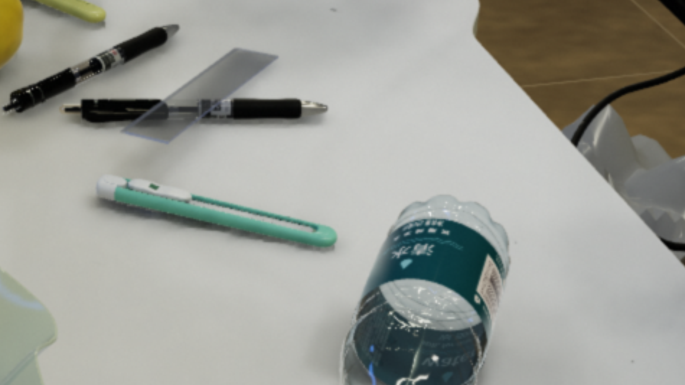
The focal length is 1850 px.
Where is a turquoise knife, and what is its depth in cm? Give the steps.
Pixel: (267, 222)
Endpoints: (96, 183), (337, 240)
Apparent size = √((337 − 96)² + (240 − 183)²) = 248 px
Physical size ≈ 12.6 cm
Depth = focal length × physical size / apparent size = 1850 × 12.6 / 248 = 94.0 cm
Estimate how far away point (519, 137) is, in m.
1.025
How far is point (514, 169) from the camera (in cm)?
99.4
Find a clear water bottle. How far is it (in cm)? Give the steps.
Pixel: (436, 353)
Endpoints: (357, 303), (488, 347)
Apparent size = √((488 − 357)² + (347 − 303)²) = 138 px
Physical size ≈ 5.9 cm
Depth = focal length × physical size / apparent size = 1850 × 5.9 / 138 = 79.1 cm
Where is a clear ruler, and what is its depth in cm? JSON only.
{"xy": [235, 62], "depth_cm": 108.2}
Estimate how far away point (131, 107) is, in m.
1.022
